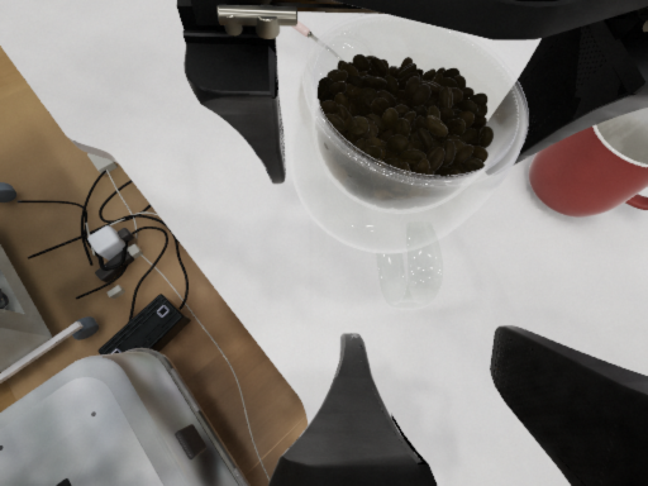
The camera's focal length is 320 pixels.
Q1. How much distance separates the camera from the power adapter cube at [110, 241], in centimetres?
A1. The depth is 99.1 cm.

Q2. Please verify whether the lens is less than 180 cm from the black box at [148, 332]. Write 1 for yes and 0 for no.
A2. 1

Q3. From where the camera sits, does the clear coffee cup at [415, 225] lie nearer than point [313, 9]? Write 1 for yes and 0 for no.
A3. 0

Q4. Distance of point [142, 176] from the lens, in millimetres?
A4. The depth is 335 mm.

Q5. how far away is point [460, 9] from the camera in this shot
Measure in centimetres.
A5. The camera is 6.8 cm from point [460, 9].

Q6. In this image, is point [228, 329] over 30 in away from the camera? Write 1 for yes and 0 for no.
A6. 1

